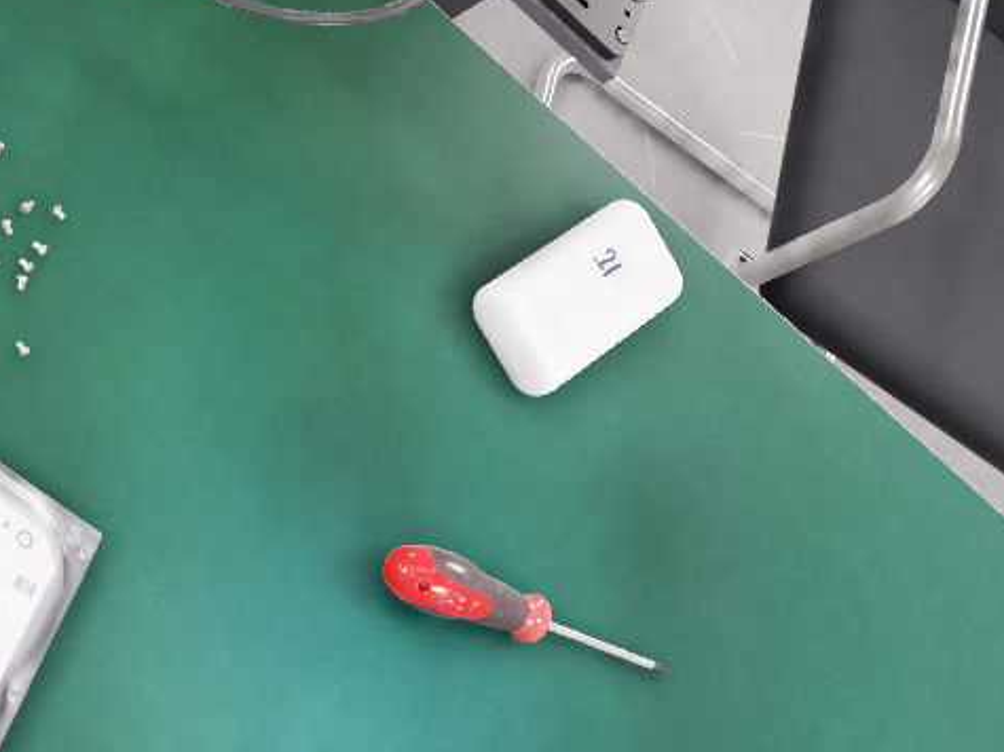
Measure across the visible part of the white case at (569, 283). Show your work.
True span ≈ 7.0 cm
Edge pixels: (545, 246), (611, 345)
Apparent span = √((611 − 545)² + (345 − 246)²) = 119 px
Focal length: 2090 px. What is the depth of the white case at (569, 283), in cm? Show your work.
Depth = focal length × true span / apparent span = 2090 × 7.0 / 119 = 122.9 cm
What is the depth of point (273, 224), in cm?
111.1
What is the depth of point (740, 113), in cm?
258.3
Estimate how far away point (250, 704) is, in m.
1.02
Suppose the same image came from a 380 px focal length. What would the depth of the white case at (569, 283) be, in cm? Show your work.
Depth = focal length × true span / apparent span = 380 × 7.0 / 119 = 22.4 cm
